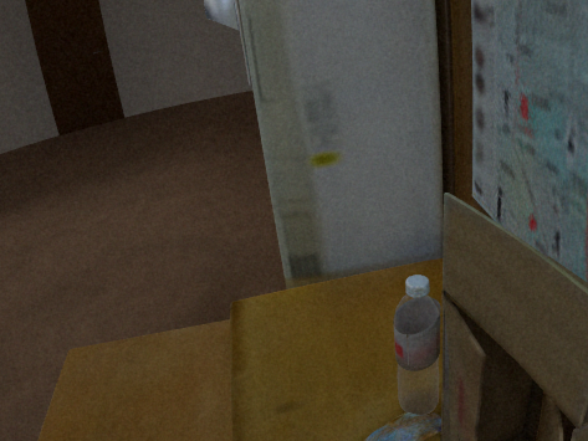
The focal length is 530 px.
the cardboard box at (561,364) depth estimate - 13.6 in
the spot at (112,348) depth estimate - 44.1 in
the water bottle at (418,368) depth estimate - 27.3 in
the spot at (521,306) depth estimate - 15.3 in
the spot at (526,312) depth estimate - 15.1 in
